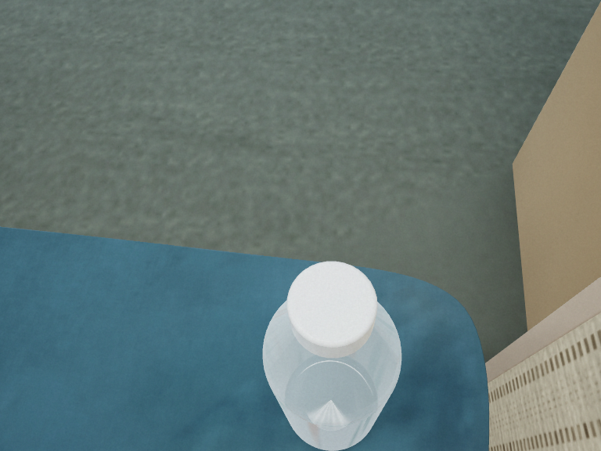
Prompt: Is the surface at (x=226, y=304) at a shallower depth than the surface at (x=500, y=439)? Reply YES or NO.
Response: YES.

Prompt: Where along the depth axis is the surface at (x=88, y=315), counting from the camera?
Response: Roughly 33.6 centimetres from the viewpoint.

Prompt: What's the additional depth of the surface at (x=17, y=260) compared with the surface at (x=109, y=376)?
Response: Something like 4.9 centimetres.

Prompt: So how far is the surface at (x=88, y=315) from the surface at (x=109, y=376)?
Response: Straight line: 4.9 centimetres.

